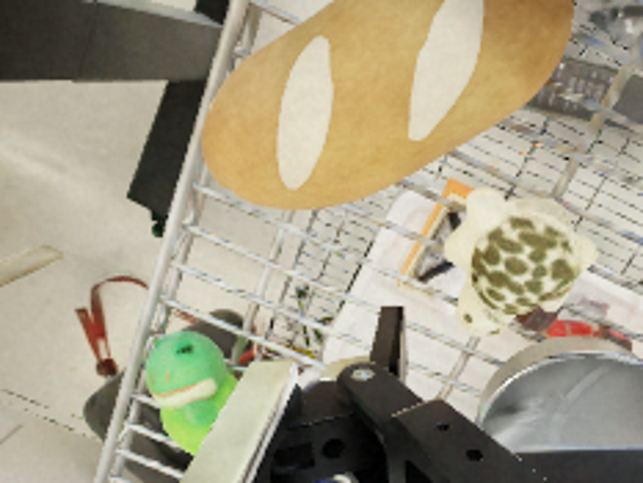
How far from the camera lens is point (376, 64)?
0.564 ft

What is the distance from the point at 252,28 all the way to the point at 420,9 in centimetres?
10.2

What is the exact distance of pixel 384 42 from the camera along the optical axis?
0.170 meters

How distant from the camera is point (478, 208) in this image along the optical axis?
0.202 metres

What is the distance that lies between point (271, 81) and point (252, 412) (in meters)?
0.120

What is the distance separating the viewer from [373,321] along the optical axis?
0.711 meters

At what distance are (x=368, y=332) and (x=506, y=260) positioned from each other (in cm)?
53.1

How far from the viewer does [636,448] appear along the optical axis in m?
0.085

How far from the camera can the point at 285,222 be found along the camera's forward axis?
25.2 centimetres

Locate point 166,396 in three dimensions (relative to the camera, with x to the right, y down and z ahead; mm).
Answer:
(-65, 70, 250)

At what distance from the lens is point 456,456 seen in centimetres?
8.0

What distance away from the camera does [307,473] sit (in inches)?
4.47

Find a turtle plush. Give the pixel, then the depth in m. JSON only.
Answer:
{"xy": [514, 247], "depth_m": 0.198}

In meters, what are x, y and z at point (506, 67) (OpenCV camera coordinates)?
(0.061, -0.055, 0.171)
